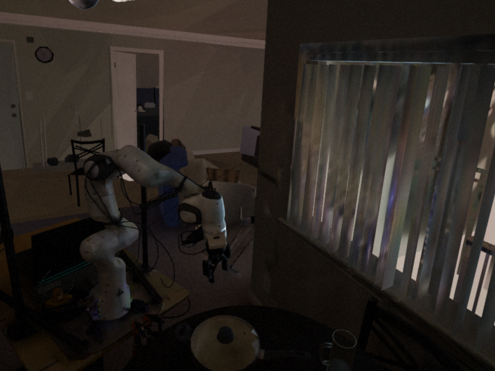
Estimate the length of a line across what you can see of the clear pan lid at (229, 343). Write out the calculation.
Real size ≈ 26.5 cm
Endpoints: (190, 343), (259, 343)
Size in the image = 259 - 190 = 69 px
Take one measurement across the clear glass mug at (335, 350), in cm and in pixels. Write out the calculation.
Real size ≈ 12.7 cm
Endpoints: (319, 350), (354, 350)
Size in the image = 354 - 319 = 35 px
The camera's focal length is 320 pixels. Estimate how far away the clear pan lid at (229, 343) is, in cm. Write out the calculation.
Distance from the camera = focal length × real size / size in the image = 320 × 26.5 / 69 = 122.9 cm
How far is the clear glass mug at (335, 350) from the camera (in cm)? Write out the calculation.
Distance from the camera = focal length × real size / size in the image = 320 × 12.7 / 35 = 116.1 cm
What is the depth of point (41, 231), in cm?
212.1
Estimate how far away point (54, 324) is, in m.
1.331
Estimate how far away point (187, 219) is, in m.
1.161
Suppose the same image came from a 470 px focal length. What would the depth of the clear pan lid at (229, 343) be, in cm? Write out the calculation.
Distance from the camera = focal length × real size / size in the image = 470 × 26.5 / 69 = 180.5 cm
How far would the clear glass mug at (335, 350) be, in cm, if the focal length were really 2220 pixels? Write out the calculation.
Distance from the camera = focal length × real size / size in the image = 2220 × 12.7 / 35 = 805.5 cm
